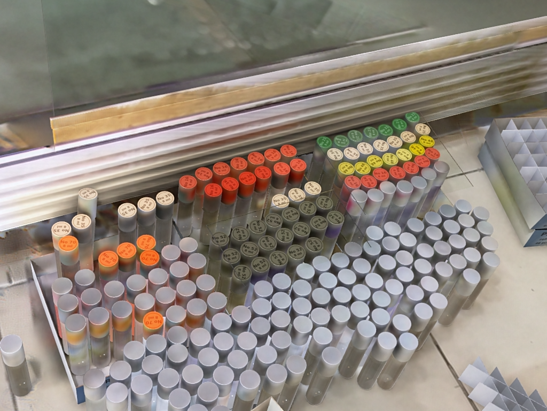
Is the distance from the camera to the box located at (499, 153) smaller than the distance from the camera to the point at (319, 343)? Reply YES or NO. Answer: NO
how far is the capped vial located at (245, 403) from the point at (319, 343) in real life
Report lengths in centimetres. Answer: Somewhere around 8.2 centimetres.
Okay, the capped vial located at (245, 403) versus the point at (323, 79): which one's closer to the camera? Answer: The nearer one is the capped vial located at (245, 403).
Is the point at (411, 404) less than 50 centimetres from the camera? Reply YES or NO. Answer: NO
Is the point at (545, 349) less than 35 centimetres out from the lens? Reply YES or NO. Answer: NO
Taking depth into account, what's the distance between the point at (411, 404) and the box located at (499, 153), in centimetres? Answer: Around 33.8 centimetres, point to point.
